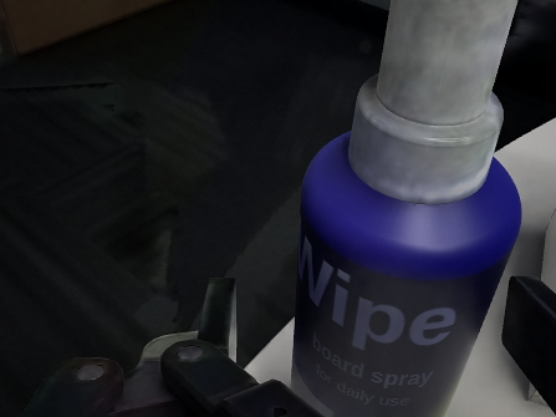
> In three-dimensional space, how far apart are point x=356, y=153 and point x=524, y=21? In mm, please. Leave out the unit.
863
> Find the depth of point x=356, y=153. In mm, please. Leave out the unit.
124
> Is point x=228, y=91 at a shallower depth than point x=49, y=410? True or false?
False
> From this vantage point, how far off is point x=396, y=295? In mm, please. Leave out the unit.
124
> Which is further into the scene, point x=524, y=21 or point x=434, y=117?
point x=524, y=21
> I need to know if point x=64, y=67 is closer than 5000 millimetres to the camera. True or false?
True
